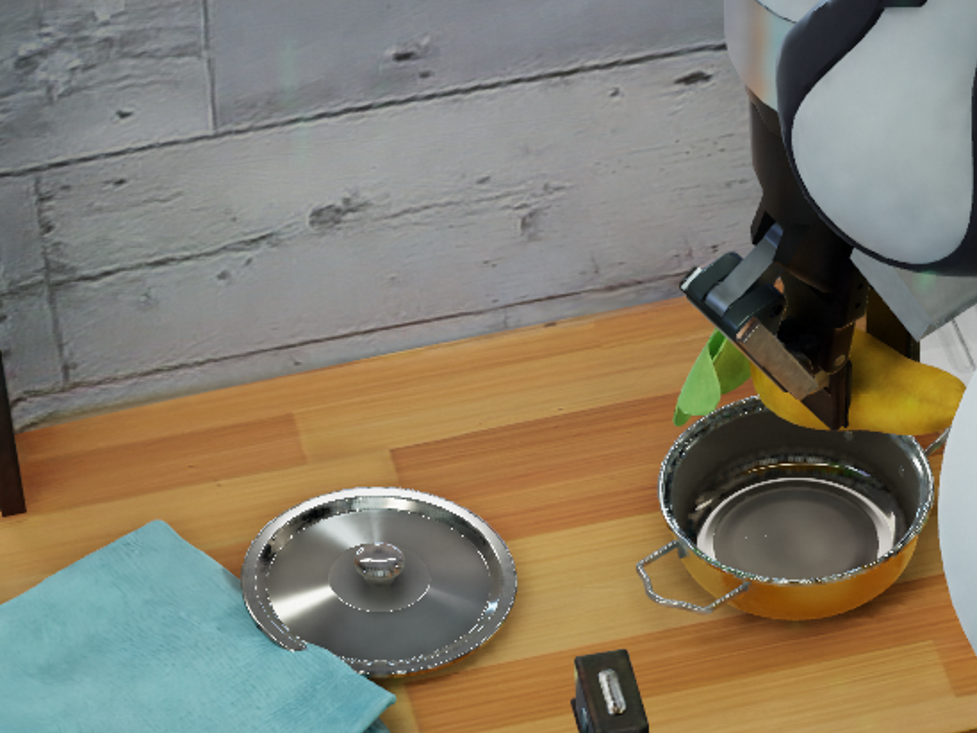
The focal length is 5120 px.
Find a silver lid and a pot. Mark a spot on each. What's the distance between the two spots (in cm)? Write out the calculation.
Silver lid: pixel (412, 598), depth ≈ 183.3 cm
Pot: pixel (829, 535), depth ≈ 186.1 cm
Gap in the image plane ≈ 15.2 cm
Depth gap = 186.1 - 183.3 = 2.8 cm
Distance = √(gap in the image plane² + depth gap²) = √(15.2² + 2.8²) = 15.5 cm
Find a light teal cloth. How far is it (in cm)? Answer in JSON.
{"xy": [147, 646], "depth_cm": 181.7}
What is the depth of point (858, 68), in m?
1.456
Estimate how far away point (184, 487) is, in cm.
188.8
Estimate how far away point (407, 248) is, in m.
1.909
